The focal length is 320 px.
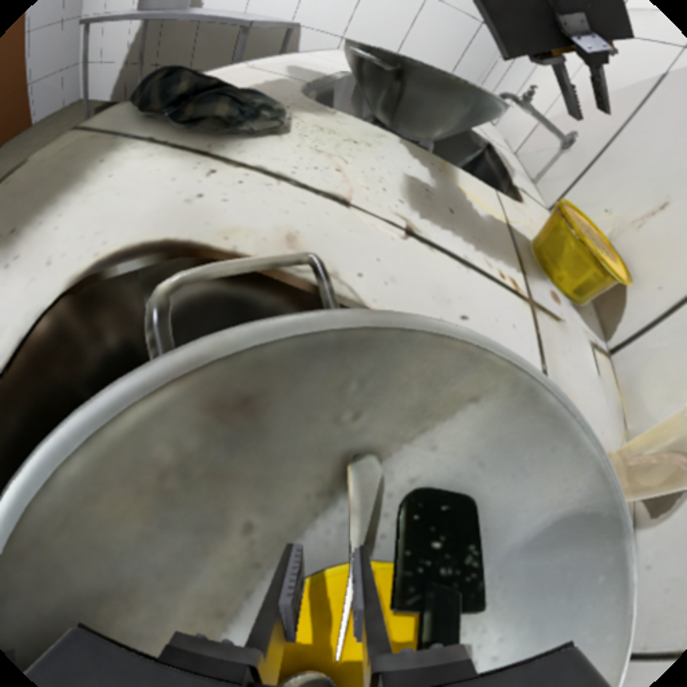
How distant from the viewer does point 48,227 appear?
0.121 metres

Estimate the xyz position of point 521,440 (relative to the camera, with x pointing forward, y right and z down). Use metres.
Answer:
(0.167, 0.109, 0.060)

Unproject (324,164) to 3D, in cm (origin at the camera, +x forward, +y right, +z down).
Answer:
(23.6, -1.6, -15.0)

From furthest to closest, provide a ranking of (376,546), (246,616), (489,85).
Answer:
(489,85) → (376,546) → (246,616)

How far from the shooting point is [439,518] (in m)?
0.160

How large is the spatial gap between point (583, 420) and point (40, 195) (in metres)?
0.375

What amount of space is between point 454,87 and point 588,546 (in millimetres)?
540

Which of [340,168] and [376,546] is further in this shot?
[340,168]

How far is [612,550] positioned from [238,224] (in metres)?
0.322

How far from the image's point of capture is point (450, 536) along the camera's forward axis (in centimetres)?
15.1

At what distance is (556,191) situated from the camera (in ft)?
1.502

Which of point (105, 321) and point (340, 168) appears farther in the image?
point (340, 168)

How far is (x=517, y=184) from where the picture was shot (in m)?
0.459

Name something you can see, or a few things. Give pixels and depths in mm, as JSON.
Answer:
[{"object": "large metal bowl", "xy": [413, 117], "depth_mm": 420}, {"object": "bunched dark cloth", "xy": [185, 95], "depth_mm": 198}, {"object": "metal utensil", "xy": [368, 471], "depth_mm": 160}, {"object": "black spatula", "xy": [436, 522], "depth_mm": 158}, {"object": "yellow soap tub", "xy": [546, 248], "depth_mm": 283}, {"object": "tap", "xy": [523, 101], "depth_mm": 399}]

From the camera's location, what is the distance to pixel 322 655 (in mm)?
120

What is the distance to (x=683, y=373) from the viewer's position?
0.174 metres

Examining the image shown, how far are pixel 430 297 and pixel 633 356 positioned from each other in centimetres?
27.0

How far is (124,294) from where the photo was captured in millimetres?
152
